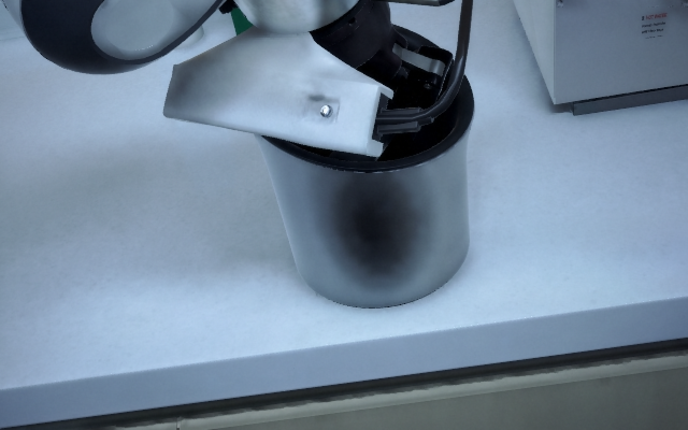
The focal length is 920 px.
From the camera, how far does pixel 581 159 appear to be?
812mm

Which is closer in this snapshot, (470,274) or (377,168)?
(377,168)

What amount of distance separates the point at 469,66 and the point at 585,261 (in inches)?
12.41

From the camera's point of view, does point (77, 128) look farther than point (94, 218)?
Yes

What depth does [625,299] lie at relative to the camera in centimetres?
67.8

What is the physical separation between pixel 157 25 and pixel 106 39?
0.024 m

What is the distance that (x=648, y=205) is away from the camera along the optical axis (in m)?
0.753

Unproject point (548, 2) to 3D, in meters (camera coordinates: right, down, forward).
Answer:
(0.180, -0.186, 0.805)

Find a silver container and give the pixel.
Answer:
[391, 219]

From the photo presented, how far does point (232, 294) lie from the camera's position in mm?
745

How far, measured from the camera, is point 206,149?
2.984ft

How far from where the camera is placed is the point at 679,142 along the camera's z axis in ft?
2.657

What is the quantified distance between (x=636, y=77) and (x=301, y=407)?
422 mm

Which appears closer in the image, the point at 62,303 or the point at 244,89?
the point at 244,89

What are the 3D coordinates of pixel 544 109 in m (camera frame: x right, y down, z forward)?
(0.192, -0.101, 0.879)

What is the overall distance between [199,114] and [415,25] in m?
0.570

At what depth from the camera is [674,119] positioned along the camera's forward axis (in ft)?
2.742

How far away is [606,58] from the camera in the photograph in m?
0.821
